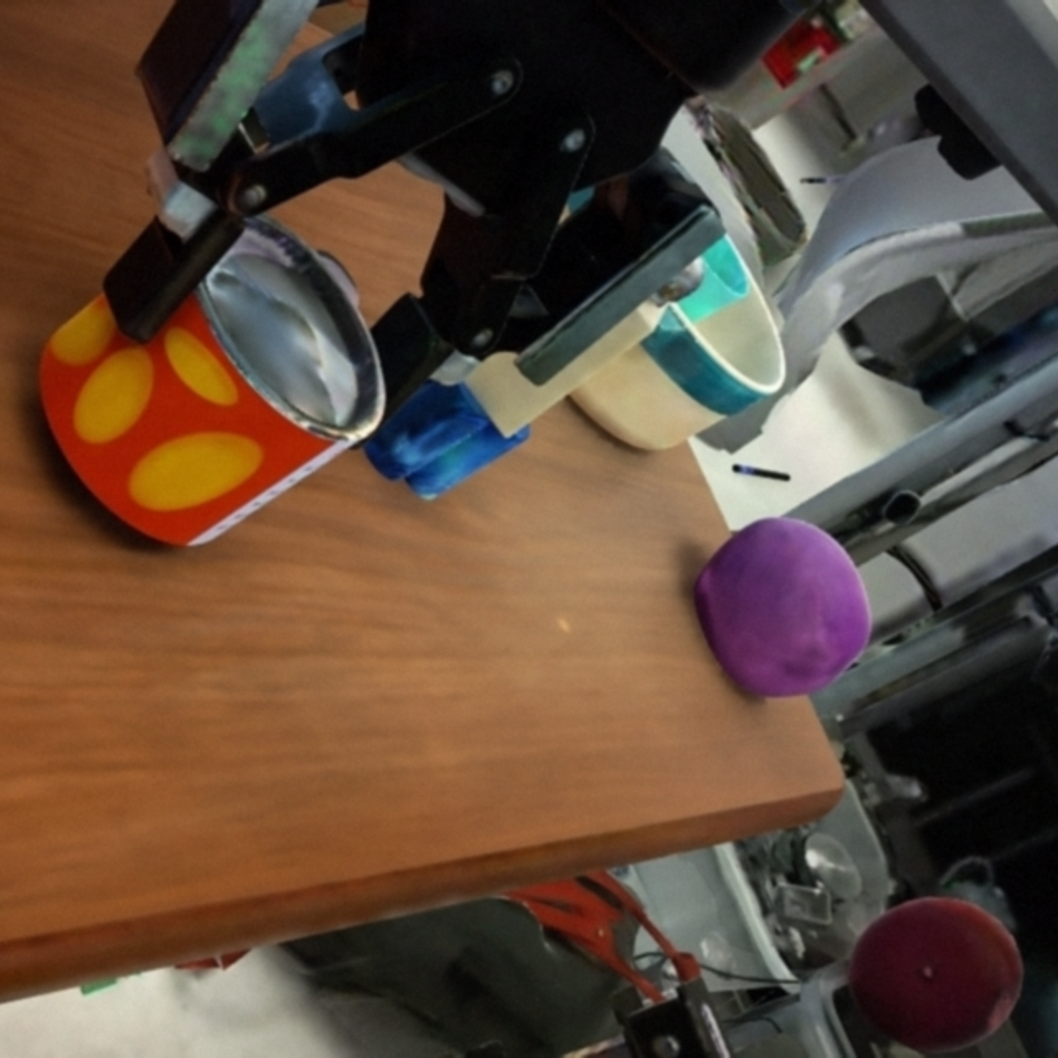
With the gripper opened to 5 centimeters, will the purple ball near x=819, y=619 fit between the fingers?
No

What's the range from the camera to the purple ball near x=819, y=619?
Around 61.6 centimeters

